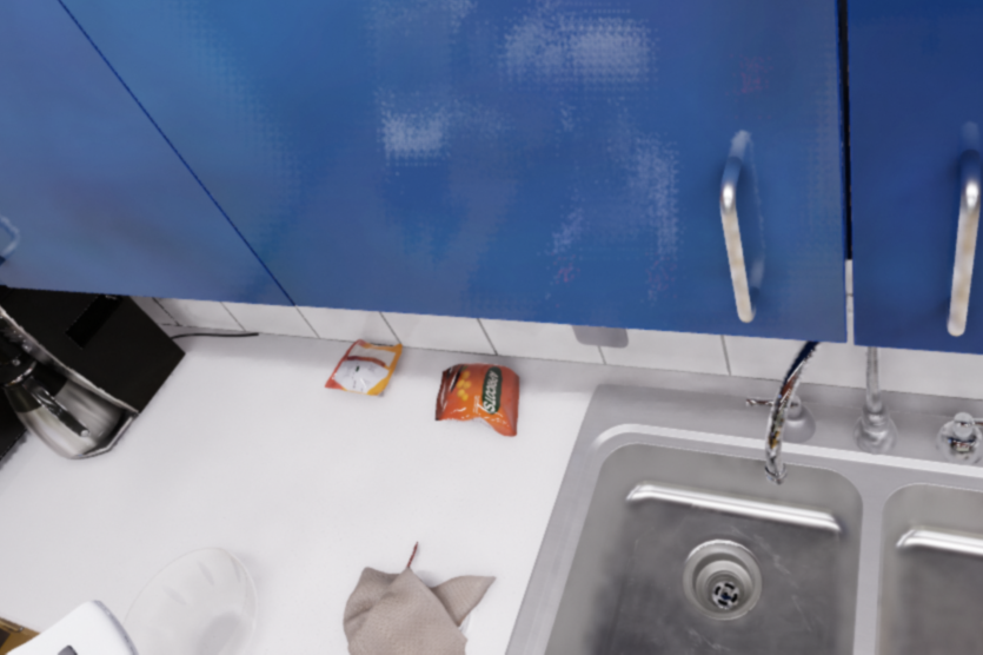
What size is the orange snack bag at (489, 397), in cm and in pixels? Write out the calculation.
True size ≈ 13.4 cm
Edges: (440, 388), (519, 403)
Apparent size = √((519 − 440)² + (403 − 388)²) = 80 px
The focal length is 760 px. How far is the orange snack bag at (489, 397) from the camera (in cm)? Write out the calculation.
Distance from the camera = focal length × true size / apparent size = 760 × 13.4 / 80 = 127.3 cm
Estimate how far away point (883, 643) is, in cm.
95.7
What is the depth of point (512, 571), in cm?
105.9
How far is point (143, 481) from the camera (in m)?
1.403
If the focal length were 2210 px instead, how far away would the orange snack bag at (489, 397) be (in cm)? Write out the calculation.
Distance from the camera = focal length × true size / apparent size = 2210 × 13.4 / 80 = 370.2 cm
